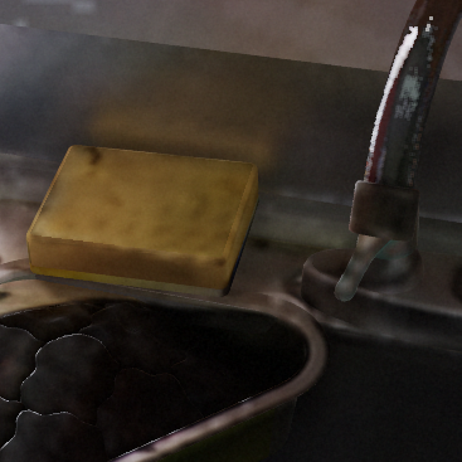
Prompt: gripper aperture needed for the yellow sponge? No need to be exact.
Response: approx. 10 centimetres

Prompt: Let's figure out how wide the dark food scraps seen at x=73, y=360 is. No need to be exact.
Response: approx. 4 centimetres

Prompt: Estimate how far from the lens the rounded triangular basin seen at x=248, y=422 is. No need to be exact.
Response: approx. 71 centimetres

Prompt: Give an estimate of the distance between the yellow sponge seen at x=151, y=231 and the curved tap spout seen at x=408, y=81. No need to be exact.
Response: approx. 24 centimetres

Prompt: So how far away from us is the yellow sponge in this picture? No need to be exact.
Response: approx. 76 centimetres

